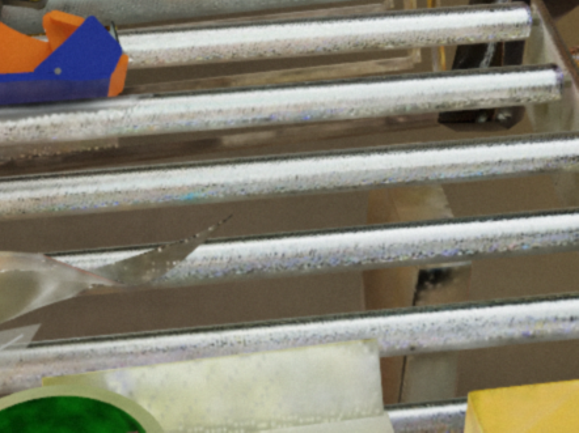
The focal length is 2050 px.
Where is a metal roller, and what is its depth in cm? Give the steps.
Location: (481, 234)
Edge pixels: (324, 229), (328, 273)
Span in pixels = √((328 - 324)² + (273 - 229)²) = 44 px
Actual span ≈ 2.4 cm
Depth = focal length × actual span / span in pixels = 2050 × 2.4 / 44 = 111.8 cm
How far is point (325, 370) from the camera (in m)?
0.79
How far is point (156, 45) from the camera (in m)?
1.28
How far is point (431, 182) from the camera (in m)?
1.19
